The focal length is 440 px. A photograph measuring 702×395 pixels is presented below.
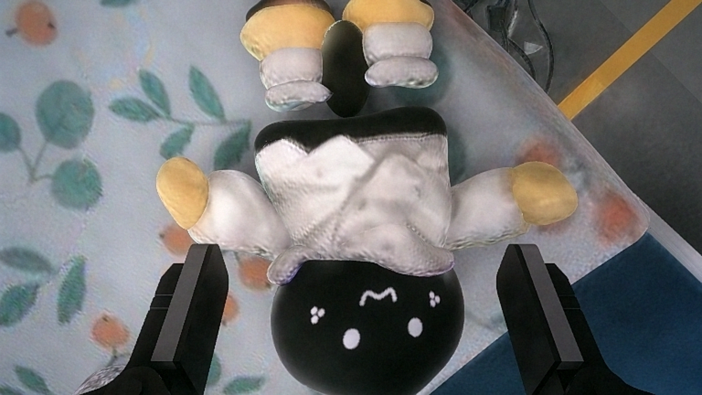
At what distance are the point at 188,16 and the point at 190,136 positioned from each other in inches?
2.21

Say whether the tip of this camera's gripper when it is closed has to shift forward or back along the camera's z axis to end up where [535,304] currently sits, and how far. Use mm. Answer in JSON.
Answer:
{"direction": "back", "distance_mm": 28}

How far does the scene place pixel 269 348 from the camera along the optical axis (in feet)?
0.850

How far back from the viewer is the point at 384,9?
0.166 m

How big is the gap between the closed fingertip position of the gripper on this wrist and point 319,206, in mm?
28

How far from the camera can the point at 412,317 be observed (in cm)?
15.8

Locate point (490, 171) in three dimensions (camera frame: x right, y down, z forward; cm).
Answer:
(5.7, -1.1, 17.9)

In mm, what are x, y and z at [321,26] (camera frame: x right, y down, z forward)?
(-12, -67, 169)

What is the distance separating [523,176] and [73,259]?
24.0 cm

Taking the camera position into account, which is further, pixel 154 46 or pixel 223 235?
pixel 154 46

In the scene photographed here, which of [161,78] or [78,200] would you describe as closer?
[161,78]

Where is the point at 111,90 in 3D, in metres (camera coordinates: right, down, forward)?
(-0.120, -0.054, 0.217)

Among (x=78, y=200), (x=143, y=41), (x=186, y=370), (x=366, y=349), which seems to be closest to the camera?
(x=186, y=370)

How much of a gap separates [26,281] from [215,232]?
0.528ft

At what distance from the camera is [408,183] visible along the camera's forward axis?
0.157 m

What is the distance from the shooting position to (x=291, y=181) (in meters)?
0.163

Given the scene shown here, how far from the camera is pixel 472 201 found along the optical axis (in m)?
0.174

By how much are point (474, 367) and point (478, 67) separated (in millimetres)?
169

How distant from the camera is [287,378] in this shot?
265 millimetres

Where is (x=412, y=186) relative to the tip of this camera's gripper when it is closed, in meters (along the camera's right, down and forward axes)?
(0.019, -0.019, 0.021)

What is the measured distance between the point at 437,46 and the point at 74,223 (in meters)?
0.214

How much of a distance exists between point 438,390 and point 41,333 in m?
0.243

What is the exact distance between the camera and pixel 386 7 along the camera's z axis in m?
0.166

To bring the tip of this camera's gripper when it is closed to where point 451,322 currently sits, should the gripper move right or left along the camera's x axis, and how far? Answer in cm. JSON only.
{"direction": "right", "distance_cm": 3.6}

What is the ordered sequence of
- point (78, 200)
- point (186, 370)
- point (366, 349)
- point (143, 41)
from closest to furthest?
point (186, 370) → point (366, 349) → point (143, 41) → point (78, 200)

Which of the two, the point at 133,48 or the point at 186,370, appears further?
the point at 133,48

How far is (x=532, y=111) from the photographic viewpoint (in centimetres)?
20.9
